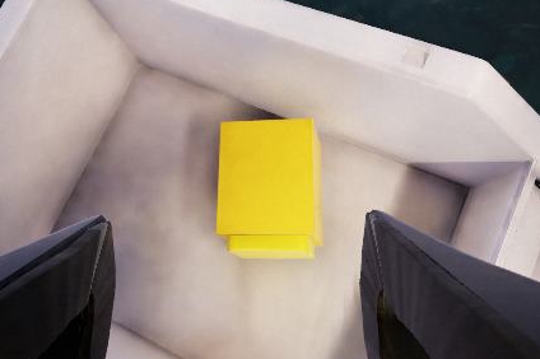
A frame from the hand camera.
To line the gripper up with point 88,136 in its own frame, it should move 6 centimetres left and 3 centimetres down.
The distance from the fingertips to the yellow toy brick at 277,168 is 9 centimetres.
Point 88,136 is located 15 centimetres from the end effector's fingertips.
